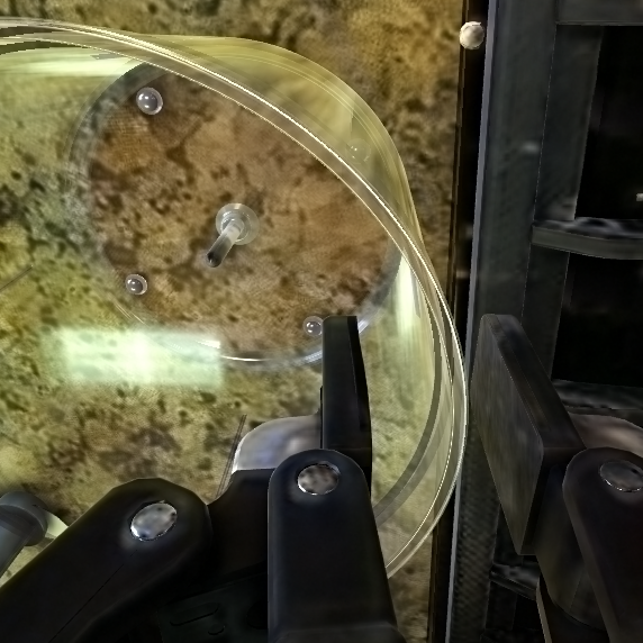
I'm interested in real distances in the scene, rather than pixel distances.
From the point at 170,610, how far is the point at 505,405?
58 millimetres

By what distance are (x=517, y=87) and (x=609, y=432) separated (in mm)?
100

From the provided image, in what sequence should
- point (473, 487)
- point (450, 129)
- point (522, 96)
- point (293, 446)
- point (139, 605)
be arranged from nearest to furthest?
point (139, 605)
point (293, 446)
point (522, 96)
point (450, 129)
point (473, 487)

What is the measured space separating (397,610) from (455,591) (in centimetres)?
5.9

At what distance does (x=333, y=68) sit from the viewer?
17.2cm

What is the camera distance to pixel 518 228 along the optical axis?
0.543 feet

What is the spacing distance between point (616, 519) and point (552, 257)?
0.394ft

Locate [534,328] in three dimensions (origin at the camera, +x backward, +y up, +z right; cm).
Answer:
(-18.4, -0.2, 6.8)

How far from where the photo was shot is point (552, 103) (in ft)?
0.491

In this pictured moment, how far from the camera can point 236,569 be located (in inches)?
2.63

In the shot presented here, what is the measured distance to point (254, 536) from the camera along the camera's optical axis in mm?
71

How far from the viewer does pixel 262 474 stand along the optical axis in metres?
0.079

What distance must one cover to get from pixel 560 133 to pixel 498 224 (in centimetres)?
2.9

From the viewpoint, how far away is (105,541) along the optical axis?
0.063m

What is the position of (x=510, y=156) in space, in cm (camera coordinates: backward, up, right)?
(-15.6, 4.5, 5.2)

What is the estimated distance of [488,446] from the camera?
105 mm

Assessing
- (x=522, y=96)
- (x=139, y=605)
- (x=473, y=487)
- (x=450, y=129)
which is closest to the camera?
(x=139, y=605)

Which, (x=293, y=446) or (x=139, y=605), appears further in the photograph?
(x=293, y=446)

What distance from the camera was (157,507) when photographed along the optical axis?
0.219 ft

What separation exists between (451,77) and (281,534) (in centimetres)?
14.9

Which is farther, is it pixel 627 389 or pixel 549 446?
pixel 627 389

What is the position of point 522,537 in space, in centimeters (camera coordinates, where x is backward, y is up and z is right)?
(-8.7, -3.2, 3.0)

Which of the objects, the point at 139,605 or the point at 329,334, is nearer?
the point at 139,605
